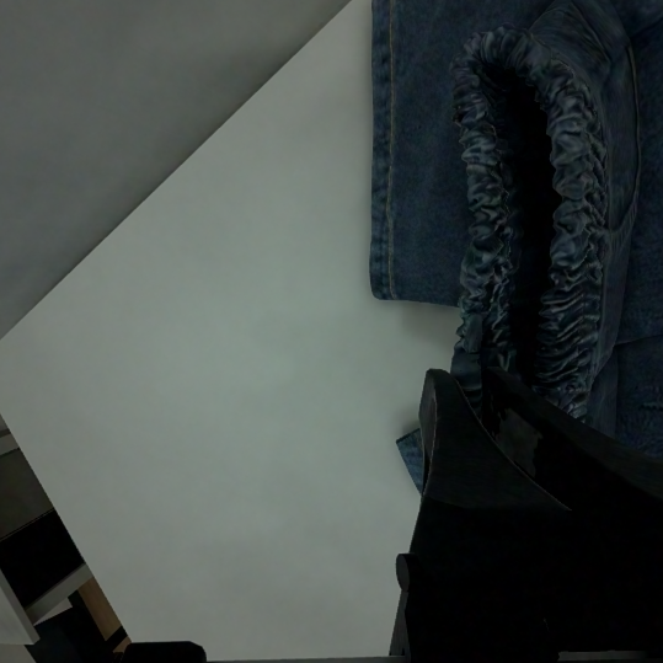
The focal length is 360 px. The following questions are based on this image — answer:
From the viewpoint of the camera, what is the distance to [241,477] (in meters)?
0.362

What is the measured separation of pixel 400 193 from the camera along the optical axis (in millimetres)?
232

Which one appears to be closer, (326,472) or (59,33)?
(59,33)

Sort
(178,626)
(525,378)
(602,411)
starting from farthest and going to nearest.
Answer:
(178,626)
(602,411)
(525,378)

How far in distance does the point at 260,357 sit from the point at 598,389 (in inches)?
9.63

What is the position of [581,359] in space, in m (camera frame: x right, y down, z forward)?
(0.095, 0.011, 0.134)

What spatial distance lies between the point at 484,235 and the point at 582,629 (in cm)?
9.8

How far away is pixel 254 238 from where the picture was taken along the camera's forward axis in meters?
0.298

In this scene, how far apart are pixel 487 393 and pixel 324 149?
0.707 ft

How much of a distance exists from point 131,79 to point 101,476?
1.435 feet

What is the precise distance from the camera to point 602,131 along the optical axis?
0.125m

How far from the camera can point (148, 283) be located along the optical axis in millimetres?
356

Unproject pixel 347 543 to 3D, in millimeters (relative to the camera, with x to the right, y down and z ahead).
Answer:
(15, 196, 325)

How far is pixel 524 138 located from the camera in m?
0.156

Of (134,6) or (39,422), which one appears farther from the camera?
(39,422)

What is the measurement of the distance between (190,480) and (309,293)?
10.25 inches

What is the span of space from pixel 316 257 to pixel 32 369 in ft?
1.399

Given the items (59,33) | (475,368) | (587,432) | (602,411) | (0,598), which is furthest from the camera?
(0,598)

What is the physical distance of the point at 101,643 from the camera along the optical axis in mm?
1354

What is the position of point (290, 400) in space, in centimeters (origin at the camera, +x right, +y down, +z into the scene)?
(-3.5, 6.1, 31.7)

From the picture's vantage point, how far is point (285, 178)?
27.6cm

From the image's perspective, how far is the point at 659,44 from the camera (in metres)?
0.156

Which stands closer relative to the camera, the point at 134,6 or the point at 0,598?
the point at 134,6
